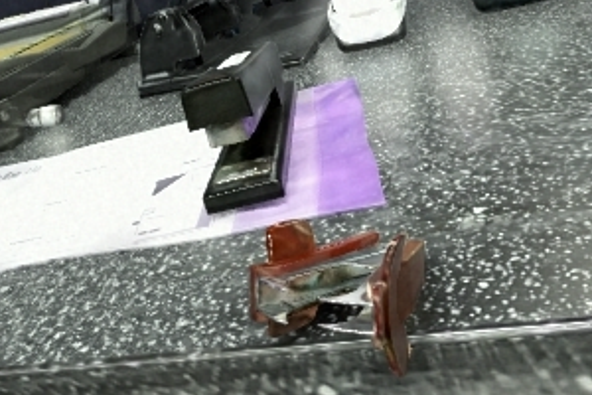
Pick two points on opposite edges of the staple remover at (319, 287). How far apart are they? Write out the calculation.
Actual size ≈ 4.9 cm
Edges: (248, 273), (414, 307)
Size in the image = √((414 − 248)² + (307 − 273)²) = 169 px
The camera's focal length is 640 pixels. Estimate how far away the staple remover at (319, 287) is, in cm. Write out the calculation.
Depth = focal length × actual size / size in the image = 640 × 4.9 / 169 = 18.6 cm
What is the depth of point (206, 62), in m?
0.558
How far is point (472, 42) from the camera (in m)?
0.444
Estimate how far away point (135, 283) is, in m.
0.259
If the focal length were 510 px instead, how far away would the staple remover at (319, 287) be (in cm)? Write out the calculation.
Depth = focal length × actual size / size in the image = 510 × 4.9 / 169 = 14.8 cm
